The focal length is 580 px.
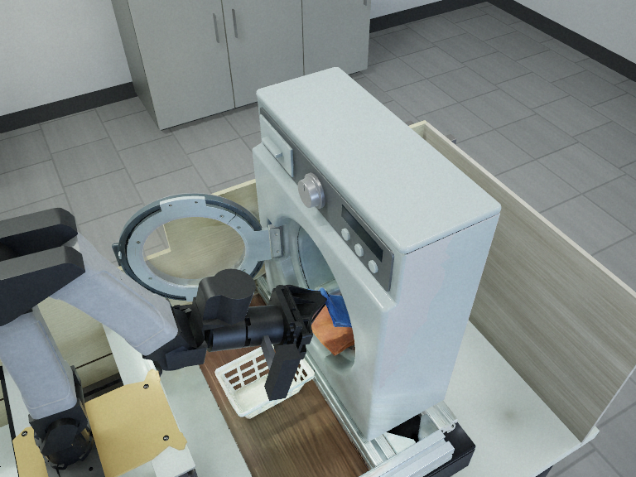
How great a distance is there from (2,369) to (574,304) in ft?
3.128

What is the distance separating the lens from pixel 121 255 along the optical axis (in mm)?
945

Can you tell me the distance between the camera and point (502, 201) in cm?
100.0

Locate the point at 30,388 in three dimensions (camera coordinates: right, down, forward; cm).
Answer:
(-34.9, 18.2, 69.7)

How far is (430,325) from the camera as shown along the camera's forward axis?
76.3 centimetres

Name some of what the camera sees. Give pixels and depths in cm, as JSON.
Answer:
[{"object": "washing machine soap drawer", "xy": [276, 146], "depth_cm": 83.0}, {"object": "washing machine dial", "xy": [314, 195], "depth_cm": 74.6}, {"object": "white plastic basket", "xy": [252, 392], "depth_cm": 102.7}]

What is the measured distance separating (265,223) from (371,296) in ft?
1.140

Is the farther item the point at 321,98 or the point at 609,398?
the point at 609,398

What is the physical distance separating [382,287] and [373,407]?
24.0 cm

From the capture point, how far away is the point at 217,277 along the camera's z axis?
758 millimetres

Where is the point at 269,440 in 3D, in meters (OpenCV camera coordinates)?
(-0.081, 0.340, 0.966)

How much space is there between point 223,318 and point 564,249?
1.778 feet

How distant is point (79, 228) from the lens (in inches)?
101.71

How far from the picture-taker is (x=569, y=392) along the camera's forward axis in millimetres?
1023

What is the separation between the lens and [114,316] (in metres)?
0.675

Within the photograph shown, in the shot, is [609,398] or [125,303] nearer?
[125,303]

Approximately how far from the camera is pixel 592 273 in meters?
0.873

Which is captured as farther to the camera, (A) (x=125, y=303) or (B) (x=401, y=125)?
(B) (x=401, y=125)
